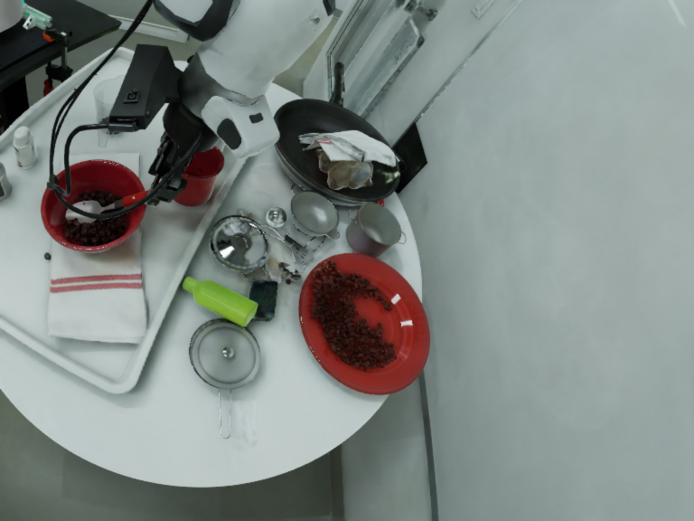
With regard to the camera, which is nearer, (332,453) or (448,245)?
(448,245)

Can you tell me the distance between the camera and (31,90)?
46.92 inches

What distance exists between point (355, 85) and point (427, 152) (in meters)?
0.58

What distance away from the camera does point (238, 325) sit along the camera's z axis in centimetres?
48.5

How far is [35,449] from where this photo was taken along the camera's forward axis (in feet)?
2.26

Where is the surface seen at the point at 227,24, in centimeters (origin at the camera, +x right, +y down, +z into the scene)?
(-10.5, -20.6, 25.6)

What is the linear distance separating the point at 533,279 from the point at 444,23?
993 millimetres

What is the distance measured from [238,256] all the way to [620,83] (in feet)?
2.43

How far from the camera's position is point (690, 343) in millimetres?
321

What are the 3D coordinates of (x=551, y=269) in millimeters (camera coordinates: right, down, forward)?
(370, 15, 577)

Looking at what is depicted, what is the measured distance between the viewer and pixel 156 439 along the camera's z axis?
376mm

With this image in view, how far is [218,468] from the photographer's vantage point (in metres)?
0.40

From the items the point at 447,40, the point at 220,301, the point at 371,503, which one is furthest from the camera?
the point at 447,40

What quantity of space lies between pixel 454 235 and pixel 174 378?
679 millimetres

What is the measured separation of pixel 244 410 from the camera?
1.491 feet

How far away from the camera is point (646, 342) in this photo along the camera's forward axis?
38.7cm

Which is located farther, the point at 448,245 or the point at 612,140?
the point at 448,245
